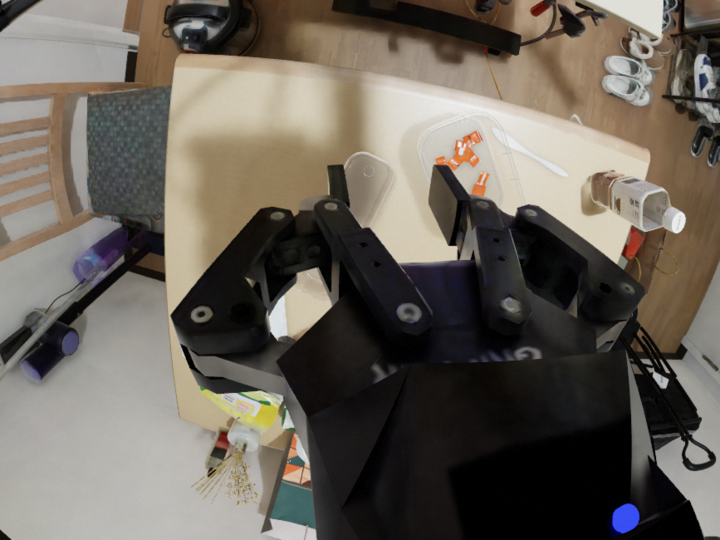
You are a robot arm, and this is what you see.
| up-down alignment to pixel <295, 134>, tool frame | down: 11.1 centimetres |
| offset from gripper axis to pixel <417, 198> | right: 12.5 centimetres, down: 20.3 centimetres |
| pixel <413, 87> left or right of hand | right |
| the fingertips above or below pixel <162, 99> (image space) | below |
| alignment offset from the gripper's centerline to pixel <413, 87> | right: 11.6 centimetres, down: 3.1 centimetres |
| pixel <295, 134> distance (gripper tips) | 43.6 centimetres |
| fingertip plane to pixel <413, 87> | 40.5 centimetres |
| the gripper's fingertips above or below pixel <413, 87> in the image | below |
